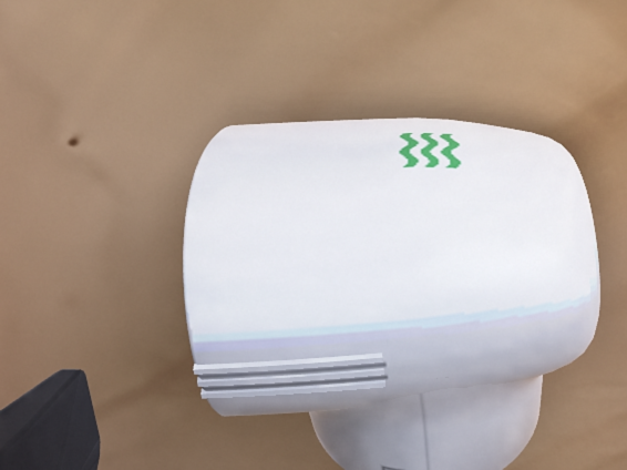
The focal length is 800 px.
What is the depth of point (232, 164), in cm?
11.3
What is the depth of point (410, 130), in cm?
11.7
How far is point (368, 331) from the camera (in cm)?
10.1
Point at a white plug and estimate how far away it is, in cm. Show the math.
Position in the image: (435, 249)
Edges: (183, 293), (600, 293)
Apparent size = 600 − 183 = 417 px
Real size ≈ 5.3 cm
Depth = focal length × real size / apparent size = 800 × 5.3 / 417 = 10.2 cm
